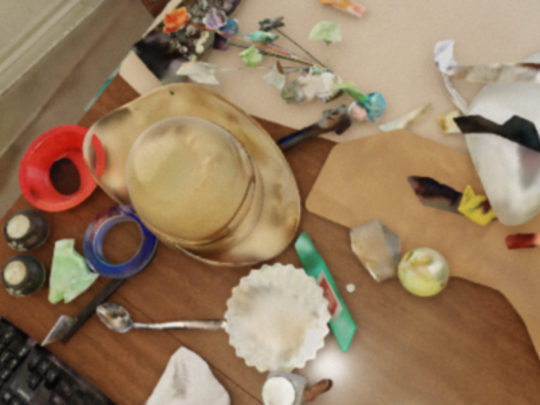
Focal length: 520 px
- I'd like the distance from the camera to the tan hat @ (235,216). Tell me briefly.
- The camera is 28.7 in from the tan hat @ (235,216).
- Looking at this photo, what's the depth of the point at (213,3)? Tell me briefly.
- Estimated at 35.9 in.
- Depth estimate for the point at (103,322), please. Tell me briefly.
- Roughly 30.8 in from the viewpoint.
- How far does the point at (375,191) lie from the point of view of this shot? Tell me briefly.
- The point at (375,191) sits about 30.6 in away.
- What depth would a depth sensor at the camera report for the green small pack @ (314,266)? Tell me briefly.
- I'd say 29.6 in.
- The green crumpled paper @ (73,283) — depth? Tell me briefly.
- Roughly 30.7 in.
